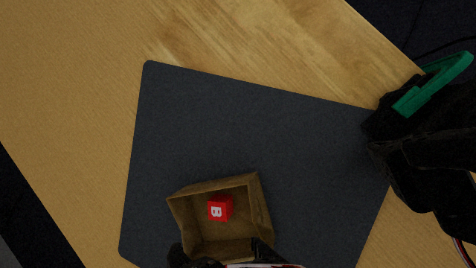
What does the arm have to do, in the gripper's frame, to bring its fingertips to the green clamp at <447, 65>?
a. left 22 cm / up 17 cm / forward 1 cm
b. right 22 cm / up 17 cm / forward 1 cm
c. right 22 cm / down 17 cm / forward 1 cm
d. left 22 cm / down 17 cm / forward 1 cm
b
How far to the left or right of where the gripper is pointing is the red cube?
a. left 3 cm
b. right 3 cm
a
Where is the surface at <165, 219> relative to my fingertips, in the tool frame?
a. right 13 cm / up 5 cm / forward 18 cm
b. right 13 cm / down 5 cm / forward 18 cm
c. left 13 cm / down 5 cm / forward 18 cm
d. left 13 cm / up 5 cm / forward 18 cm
c
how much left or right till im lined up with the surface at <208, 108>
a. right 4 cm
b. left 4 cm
b
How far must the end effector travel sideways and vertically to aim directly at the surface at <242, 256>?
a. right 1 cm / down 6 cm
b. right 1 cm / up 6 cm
a
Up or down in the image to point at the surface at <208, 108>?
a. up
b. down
a
